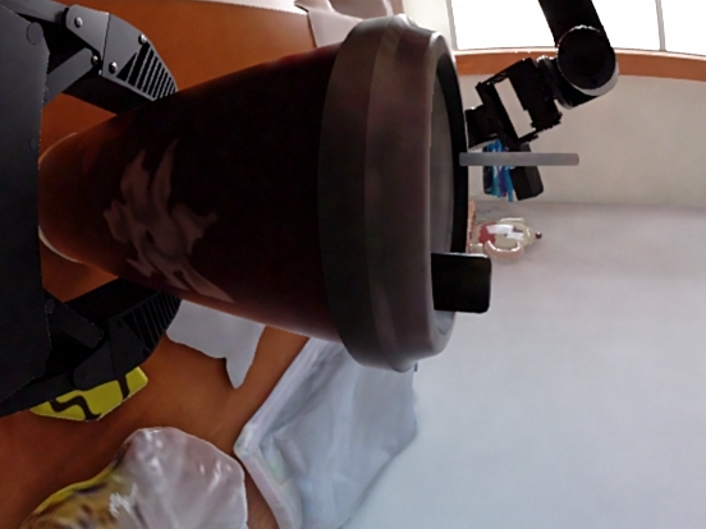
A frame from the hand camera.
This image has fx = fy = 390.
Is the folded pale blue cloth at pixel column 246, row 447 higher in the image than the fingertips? no
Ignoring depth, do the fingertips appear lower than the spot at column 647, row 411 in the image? no
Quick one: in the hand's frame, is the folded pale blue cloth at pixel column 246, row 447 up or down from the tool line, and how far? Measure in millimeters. down: 209
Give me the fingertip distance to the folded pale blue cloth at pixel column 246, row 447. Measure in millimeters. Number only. 228
